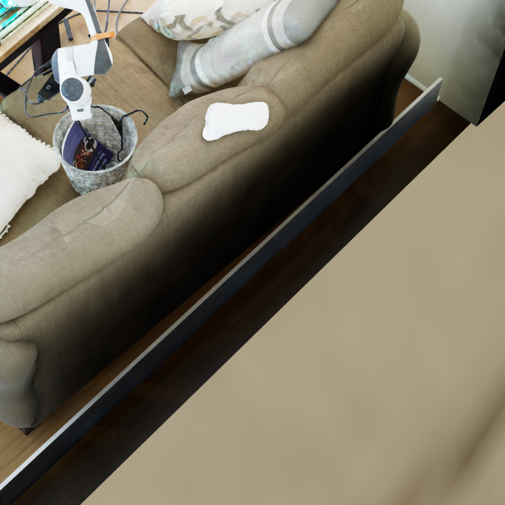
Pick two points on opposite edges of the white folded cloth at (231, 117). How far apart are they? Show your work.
Real span ≈ 21.6 cm
Edges: (205, 123), (268, 109)
Apparent span = sqrt((268 - 205)^2 + (123 - 109)^2) = 65 px
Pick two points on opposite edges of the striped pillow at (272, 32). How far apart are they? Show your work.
Real span ≈ 64.5 cm
Edges: (173, 74), (334, 6)
Apparent span = sqrt((334 - 173)^2 + (74 - 6)^2) = 175 px
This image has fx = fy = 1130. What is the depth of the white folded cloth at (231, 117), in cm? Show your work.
Distance from the camera = focal length * real span / apparent span = 1130 * 21.6 / 65 = 375.5 cm
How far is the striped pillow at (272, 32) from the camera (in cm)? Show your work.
Distance from the camera = focal length * real span / apparent span = 1130 * 64.5 / 175 = 416.5 cm
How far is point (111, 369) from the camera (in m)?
4.147
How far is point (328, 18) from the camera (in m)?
3.970
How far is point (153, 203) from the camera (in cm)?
352.6
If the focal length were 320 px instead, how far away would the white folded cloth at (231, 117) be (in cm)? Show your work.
Distance from the camera = focal length * real span / apparent span = 320 * 21.6 / 65 = 106.3 cm
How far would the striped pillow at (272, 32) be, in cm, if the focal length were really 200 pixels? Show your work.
Distance from the camera = focal length * real span / apparent span = 200 * 64.5 / 175 = 73.7 cm
